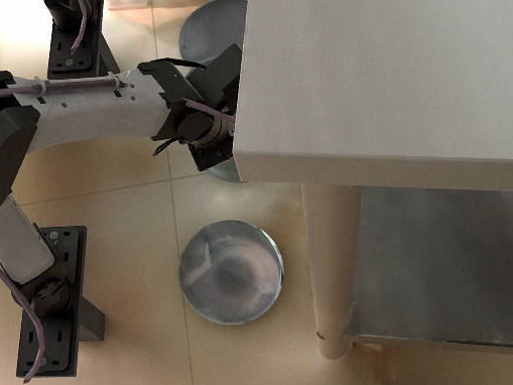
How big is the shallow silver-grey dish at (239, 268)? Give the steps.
Real size ≈ 16.5 cm
Edges: (193, 309), (268, 235)
Apparent size = √((268 - 193)² + (309 - 235)²) = 105 px
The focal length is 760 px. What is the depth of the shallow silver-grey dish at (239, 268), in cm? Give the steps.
Distance = focal length × real size / apparent size = 760 × 16.5 / 105 = 119.4 cm
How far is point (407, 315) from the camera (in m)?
0.97
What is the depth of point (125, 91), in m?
0.77
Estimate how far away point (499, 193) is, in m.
1.01
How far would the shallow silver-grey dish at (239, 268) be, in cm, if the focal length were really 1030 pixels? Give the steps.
Distance = focal length × real size / apparent size = 1030 × 16.5 / 105 = 161.9 cm
